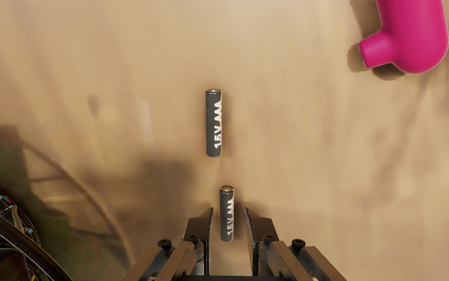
- lateral gap from the gripper to the point at 27,220: Left 15.1 cm.
- the point at 225,238 vertical offset from gripper line, end-effector frame: Down 2.5 cm.
- TCP aim correction toward the point at 21,216: Left 15.3 cm; down 0.9 cm.
- the point at 225,238 left-right offset from the gripper axis: Left 0.2 cm.
